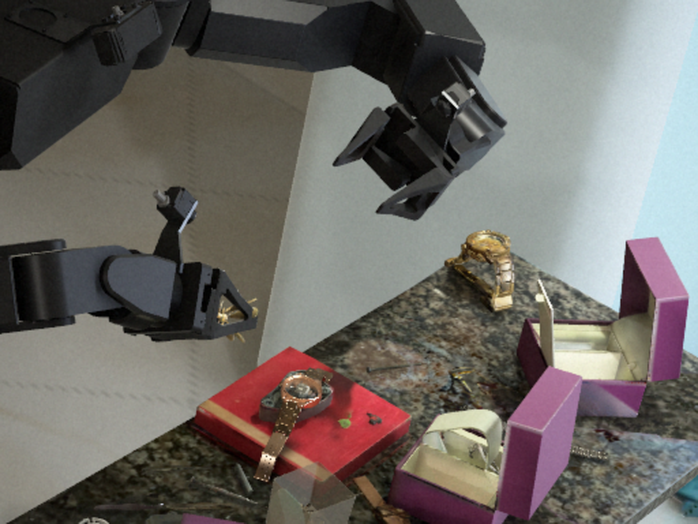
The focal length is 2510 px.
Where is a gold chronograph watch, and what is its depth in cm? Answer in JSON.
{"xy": [475, 247], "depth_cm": 279.8}
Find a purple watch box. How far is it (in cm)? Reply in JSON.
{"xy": [614, 367], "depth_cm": 272.9}
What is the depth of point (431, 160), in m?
2.62
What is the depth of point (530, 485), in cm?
241.3
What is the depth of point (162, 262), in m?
2.30
